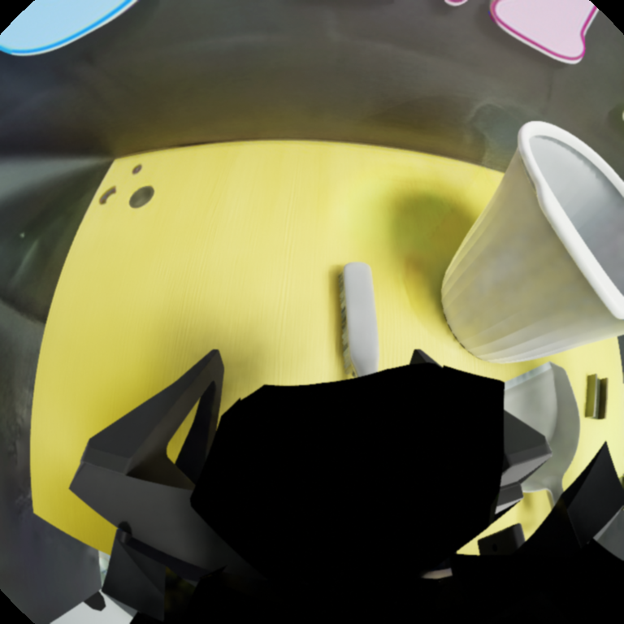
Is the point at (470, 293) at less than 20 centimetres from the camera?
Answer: no
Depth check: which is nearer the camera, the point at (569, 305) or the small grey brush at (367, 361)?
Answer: point at (569, 305)
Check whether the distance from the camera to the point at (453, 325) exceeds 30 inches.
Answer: no
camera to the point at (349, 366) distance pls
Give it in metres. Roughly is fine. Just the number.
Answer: 0.34
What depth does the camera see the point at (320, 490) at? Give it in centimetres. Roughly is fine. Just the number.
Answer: 2
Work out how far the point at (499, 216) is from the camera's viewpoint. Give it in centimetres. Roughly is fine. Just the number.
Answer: 22
